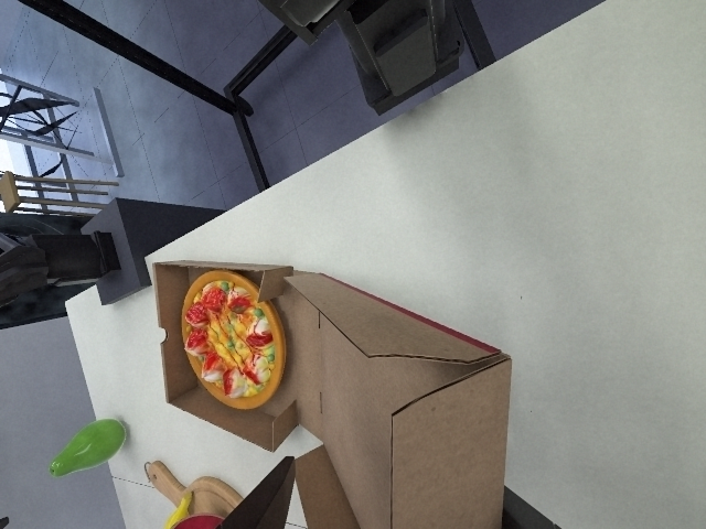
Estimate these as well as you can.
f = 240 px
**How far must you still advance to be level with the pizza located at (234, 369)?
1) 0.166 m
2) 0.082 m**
1

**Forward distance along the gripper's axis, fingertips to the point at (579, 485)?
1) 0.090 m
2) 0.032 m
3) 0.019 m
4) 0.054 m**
4

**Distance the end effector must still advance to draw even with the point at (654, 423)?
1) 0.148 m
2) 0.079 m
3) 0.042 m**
3

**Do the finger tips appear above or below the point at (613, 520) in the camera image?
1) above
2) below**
1

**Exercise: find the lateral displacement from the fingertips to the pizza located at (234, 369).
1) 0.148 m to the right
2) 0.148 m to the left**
2

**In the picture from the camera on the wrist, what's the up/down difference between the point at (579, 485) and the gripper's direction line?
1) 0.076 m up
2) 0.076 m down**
2

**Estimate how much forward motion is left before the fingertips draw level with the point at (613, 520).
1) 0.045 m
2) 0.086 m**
1

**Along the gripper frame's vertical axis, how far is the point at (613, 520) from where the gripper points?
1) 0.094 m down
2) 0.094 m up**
1

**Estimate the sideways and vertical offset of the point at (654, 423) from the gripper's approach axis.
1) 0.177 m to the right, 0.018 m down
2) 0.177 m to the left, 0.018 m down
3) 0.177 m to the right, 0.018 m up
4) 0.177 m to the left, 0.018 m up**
1

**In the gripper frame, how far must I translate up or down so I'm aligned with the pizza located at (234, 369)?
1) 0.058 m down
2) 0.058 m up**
1

